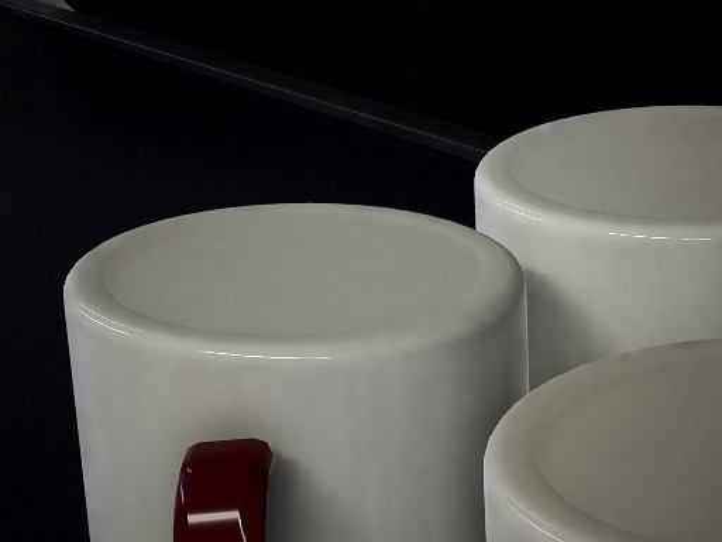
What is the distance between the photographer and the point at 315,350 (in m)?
0.334

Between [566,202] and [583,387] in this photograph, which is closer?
[583,387]

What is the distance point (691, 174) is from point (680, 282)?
0.119ft

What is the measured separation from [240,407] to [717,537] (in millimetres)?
94

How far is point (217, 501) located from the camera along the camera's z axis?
0.322 meters

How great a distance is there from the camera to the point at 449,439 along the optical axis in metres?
0.346

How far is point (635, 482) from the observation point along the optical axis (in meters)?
0.287

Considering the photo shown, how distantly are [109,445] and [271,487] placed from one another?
1.28 inches

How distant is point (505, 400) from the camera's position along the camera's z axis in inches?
13.98

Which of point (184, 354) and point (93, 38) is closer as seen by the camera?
point (184, 354)

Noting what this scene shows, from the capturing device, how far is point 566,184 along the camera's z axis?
407 millimetres

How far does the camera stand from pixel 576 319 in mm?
391

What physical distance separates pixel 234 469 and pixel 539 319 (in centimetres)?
9.3

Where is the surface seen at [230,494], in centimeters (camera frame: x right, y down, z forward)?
(-2.0, 3.4, 32.2)

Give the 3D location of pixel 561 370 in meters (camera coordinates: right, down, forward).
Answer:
(0.038, 0.019, 0.397)

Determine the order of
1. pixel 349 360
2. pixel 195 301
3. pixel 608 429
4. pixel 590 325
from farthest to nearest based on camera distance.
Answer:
pixel 590 325, pixel 195 301, pixel 349 360, pixel 608 429

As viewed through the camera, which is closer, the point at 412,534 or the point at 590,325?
the point at 412,534

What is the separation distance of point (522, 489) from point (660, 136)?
0.164 meters

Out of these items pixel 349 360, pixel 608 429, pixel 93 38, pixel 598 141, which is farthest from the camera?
pixel 93 38

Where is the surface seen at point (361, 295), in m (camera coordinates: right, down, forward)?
(0.000, 0.004, 0.357)

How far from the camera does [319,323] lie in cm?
34.5

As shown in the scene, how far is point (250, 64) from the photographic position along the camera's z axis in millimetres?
862

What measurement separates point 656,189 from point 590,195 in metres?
0.013
